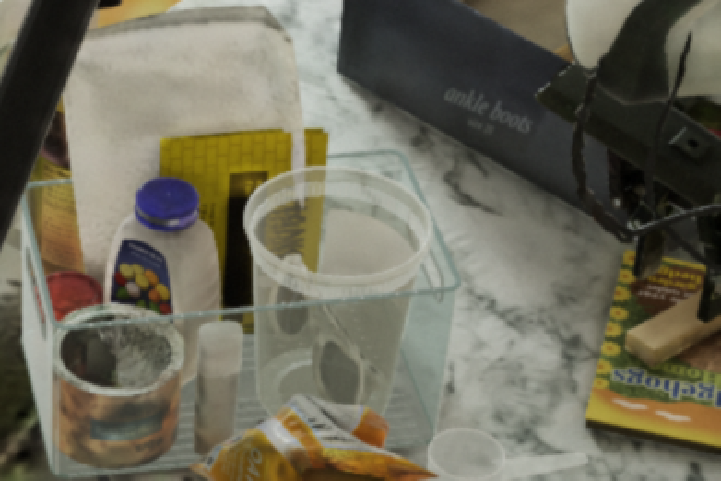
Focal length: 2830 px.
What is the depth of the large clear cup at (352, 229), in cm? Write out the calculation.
Physical size ≈ 11.7 cm
Edge pixels: (249, 240), (431, 221)
Size in the image = √((431 − 249)² + (240 − 221)²) = 183 px
Depth = focal length × physical size ÷ size in the image = 2830 × 11.7 ÷ 183 = 180.9 cm
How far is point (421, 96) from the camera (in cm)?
206.2
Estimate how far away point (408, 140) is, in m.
2.05
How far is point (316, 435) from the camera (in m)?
1.65
